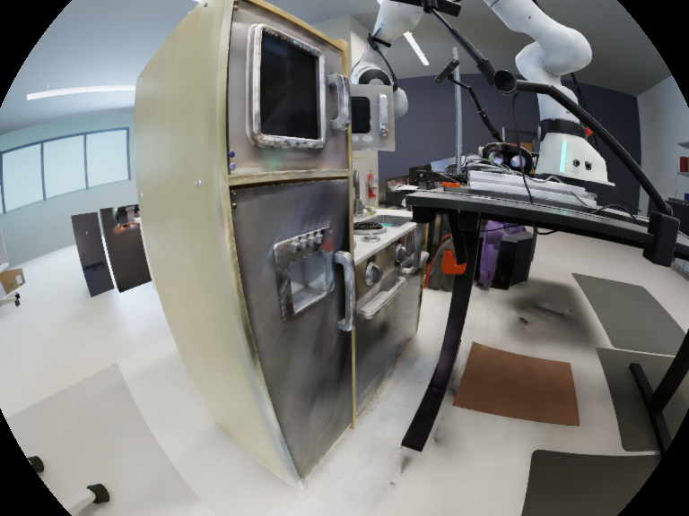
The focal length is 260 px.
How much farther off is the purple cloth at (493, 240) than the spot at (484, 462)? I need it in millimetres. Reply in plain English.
The purple cloth at (493, 240) is 977 millimetres farther back.

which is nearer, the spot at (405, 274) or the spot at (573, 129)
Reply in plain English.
Looks like the spot at (573, 129).

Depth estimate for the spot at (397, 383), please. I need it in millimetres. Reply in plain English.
Roughly 883 millimetres from the viewpoint.

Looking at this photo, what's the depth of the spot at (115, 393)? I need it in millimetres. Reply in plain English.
Estimated at 680 millimetres.

